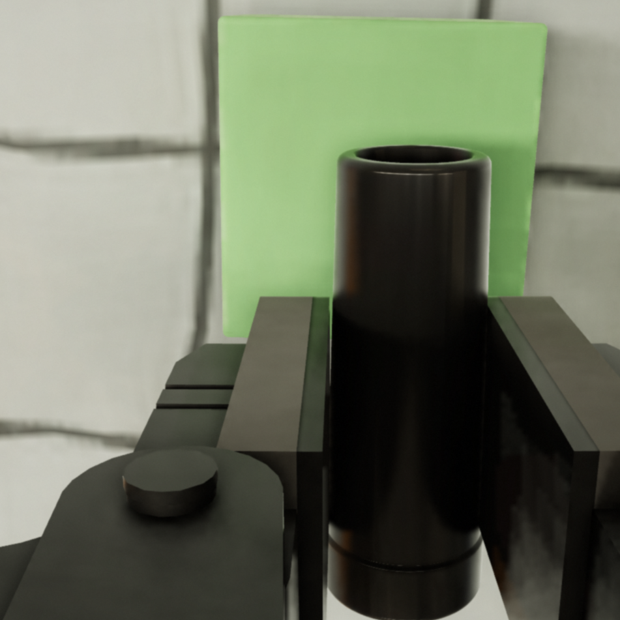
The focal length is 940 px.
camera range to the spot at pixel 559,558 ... 6 cm
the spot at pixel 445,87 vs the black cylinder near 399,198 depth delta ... 2 cm
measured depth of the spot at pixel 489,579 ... 16 cm
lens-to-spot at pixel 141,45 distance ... 14 cm
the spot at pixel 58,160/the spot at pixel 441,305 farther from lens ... the spot at pixel 58,160
